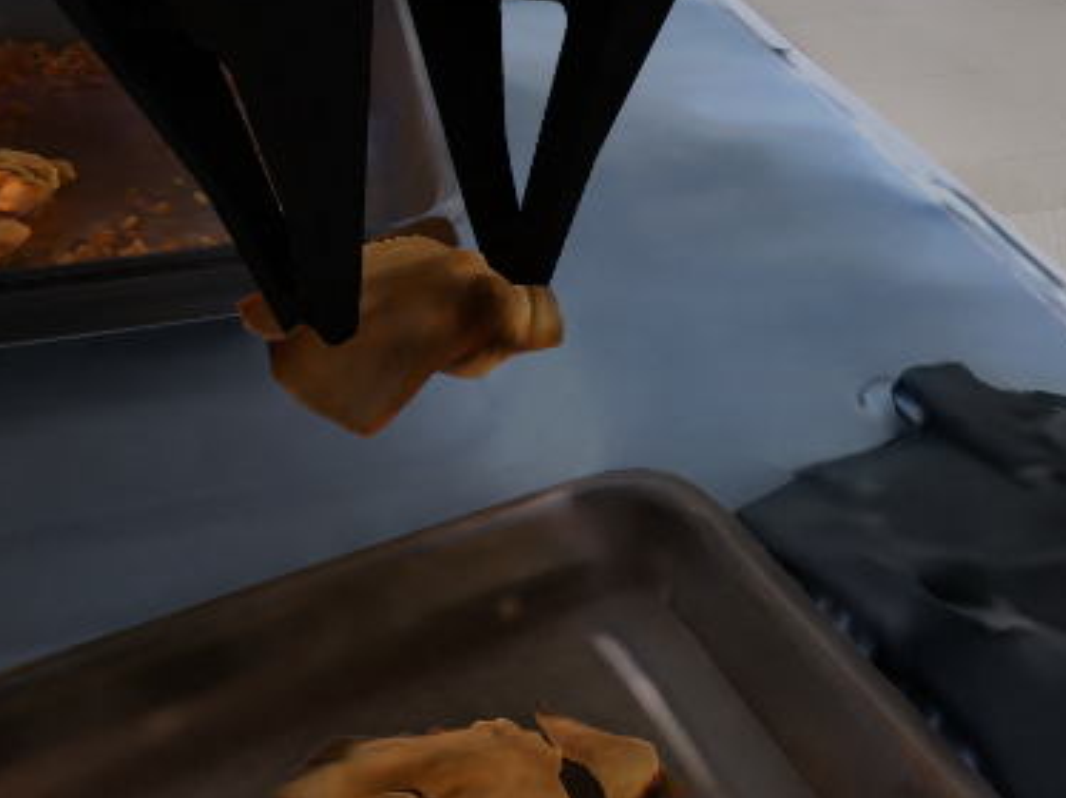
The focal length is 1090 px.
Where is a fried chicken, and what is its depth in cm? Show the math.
Location: (448, 329)
Opposite edges: (276, 381), (501, 274)
Span in pixels = √((501 - 276)² + (381 - 274)²) = 249 px
Real span ≈ 4.3 cm
Distance = focal length · real span / span in pixels = 1090 · 4.3 / 249 = 18.8 cm
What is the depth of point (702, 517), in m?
0.274
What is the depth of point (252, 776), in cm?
23.0
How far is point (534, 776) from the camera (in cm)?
21.4
